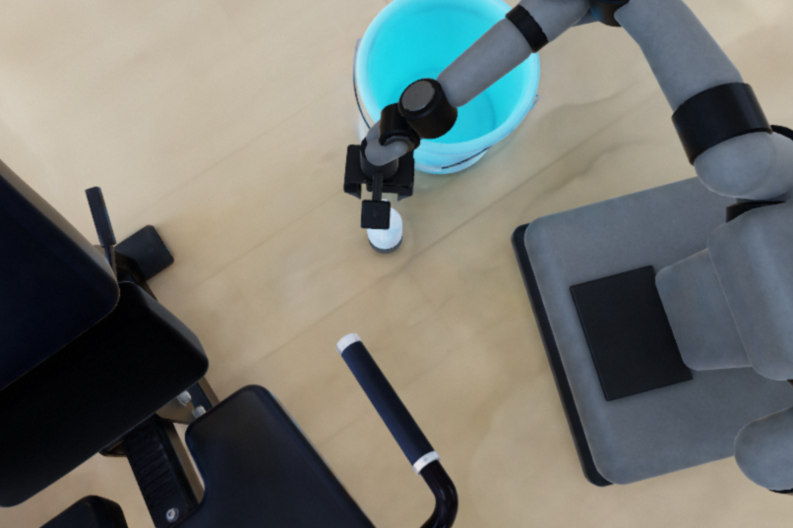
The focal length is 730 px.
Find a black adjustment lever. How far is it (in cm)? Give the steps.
Location: (107, 230)
Endpoints: (92, 187), (116, 270)
Size in pixels = √((116 − 92)² + (270 − 187)²) = 86 px
Physical size ≈ 10.9 cm
Depth = focal length × physical size ÷ size in pixels = 730 × 10.9 ÷ 86 = 92.5 cm
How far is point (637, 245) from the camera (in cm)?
126.4
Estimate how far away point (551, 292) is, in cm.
126.6
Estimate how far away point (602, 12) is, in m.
0.900
